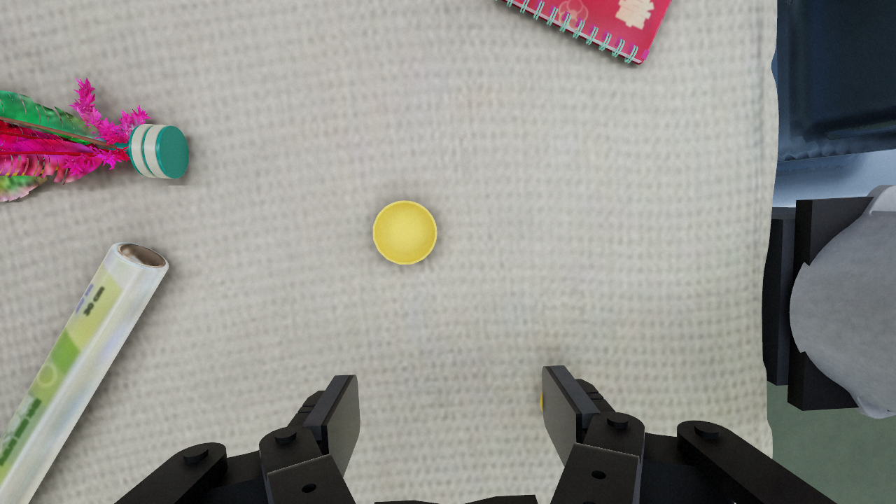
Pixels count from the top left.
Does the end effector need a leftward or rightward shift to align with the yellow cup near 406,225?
left
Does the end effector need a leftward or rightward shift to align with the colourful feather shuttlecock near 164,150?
left
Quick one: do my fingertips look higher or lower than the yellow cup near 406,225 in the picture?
lower
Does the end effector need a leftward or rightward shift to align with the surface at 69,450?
left
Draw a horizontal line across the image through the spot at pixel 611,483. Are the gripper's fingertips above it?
yes
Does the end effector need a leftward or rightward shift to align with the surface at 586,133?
right
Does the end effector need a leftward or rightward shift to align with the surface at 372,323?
left
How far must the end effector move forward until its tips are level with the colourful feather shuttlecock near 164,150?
~0.164 m
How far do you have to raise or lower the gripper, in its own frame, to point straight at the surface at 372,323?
0.029 m down
